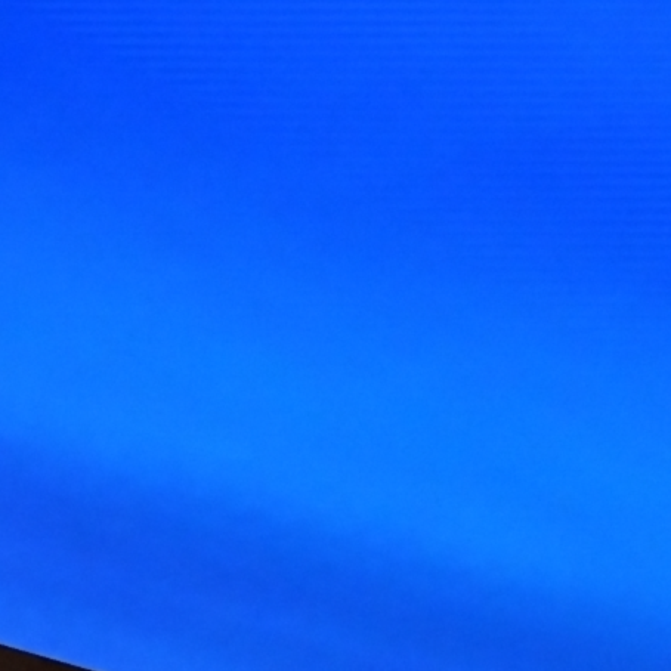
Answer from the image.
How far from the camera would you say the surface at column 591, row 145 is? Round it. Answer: 9 cm
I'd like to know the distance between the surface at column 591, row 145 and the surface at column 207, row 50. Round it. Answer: 2 cm
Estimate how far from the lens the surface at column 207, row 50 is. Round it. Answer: 9 cm
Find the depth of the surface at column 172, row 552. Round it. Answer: 7 cm
